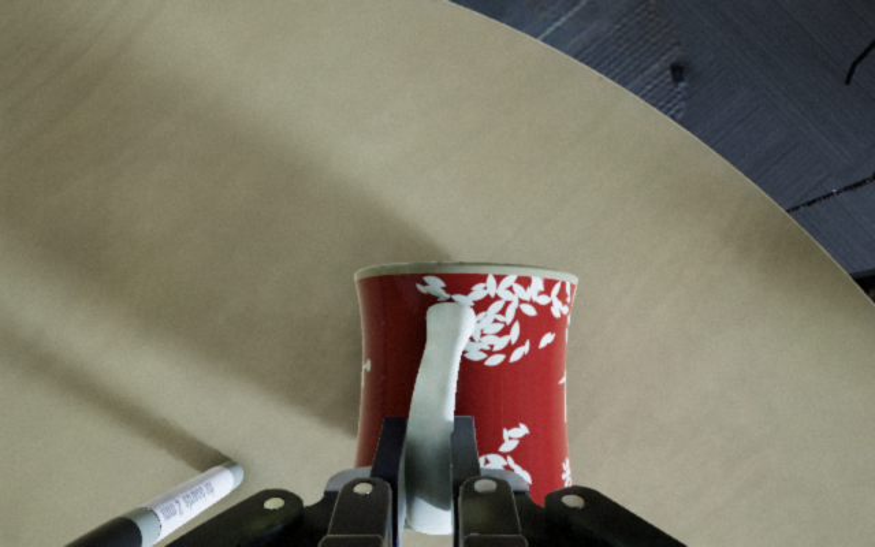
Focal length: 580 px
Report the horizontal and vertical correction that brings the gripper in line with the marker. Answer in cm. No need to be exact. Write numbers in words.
nine centimetres left, then four centimetres down
